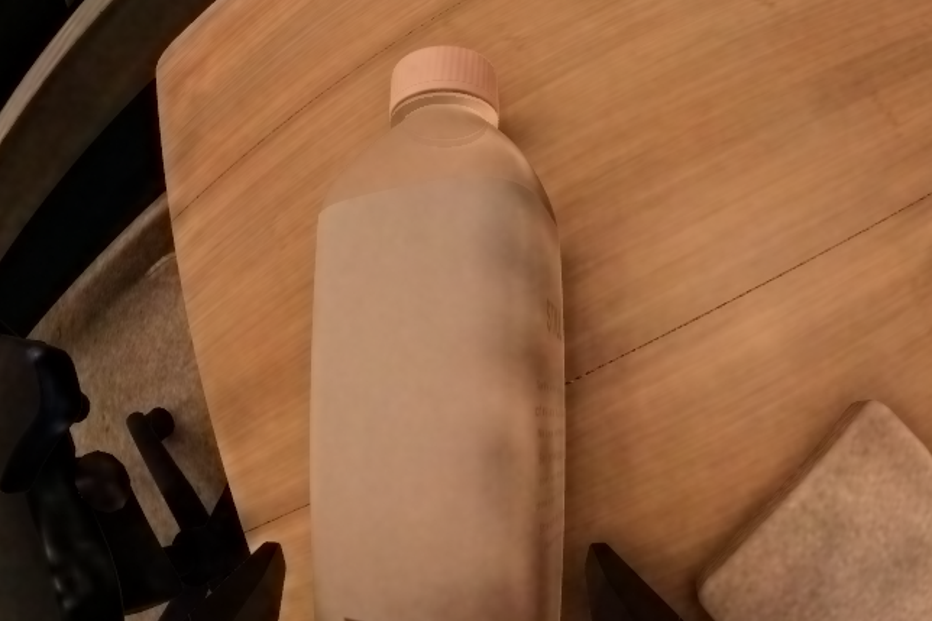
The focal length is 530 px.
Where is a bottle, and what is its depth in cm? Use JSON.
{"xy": [407, 568], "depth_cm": 10.6}
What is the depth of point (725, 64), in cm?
13.4
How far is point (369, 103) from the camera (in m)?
0.19
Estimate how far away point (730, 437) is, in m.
0.13
